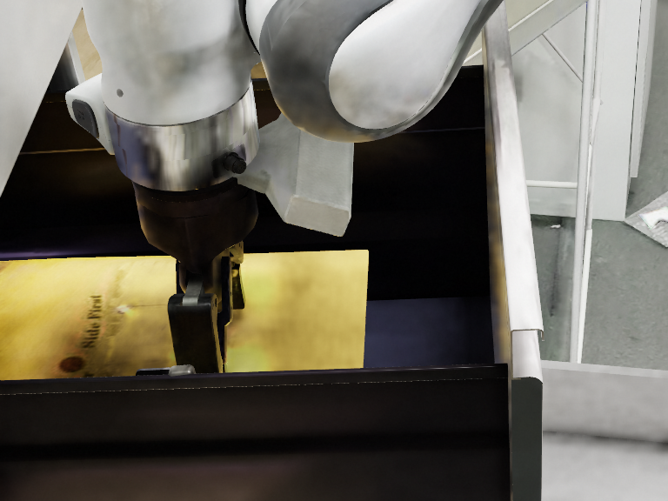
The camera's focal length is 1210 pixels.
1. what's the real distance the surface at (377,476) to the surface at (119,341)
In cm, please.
About 25.5 centimeters.
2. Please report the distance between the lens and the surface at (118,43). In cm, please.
About 64.8 centimeters.
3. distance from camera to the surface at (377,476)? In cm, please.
About 70.8 centimeters.
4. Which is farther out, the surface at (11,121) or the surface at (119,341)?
The surface at (119,341).
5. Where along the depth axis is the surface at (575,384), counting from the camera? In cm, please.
About 112.2 centimeters.
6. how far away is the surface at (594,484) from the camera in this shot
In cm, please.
About 111.6 centimeters.
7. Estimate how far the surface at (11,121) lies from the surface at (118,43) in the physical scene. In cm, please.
About 12.2 centimeters.
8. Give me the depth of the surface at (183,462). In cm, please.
About 71.0 centimeters.
